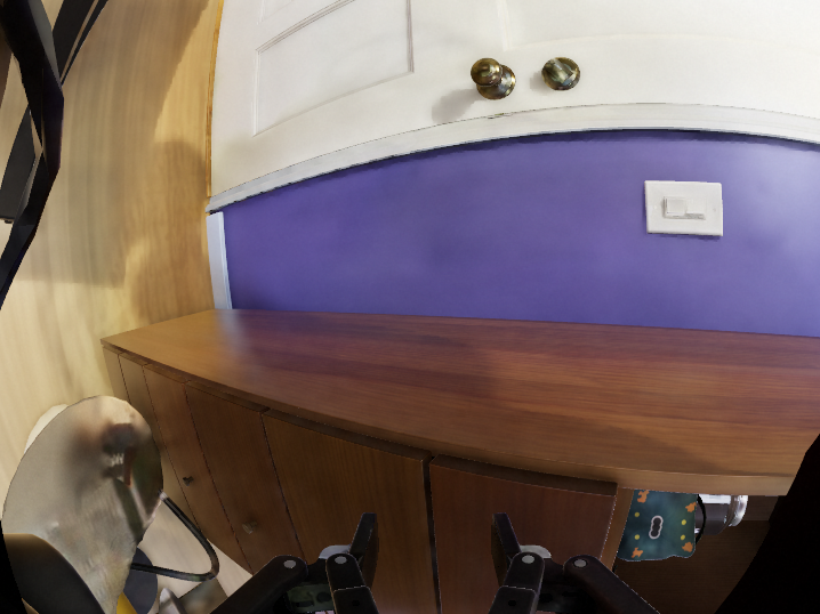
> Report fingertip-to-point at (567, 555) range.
108 mm
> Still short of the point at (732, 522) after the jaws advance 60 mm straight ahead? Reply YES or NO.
YES
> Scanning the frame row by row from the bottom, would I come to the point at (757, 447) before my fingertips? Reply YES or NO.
NO
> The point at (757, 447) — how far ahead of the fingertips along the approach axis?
13 mm
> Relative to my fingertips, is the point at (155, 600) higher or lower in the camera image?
lower
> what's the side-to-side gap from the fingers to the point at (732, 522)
right: 343 mm
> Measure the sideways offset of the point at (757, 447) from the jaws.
right: 216 mm
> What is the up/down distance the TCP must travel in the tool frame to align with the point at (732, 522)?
down: 129 mm
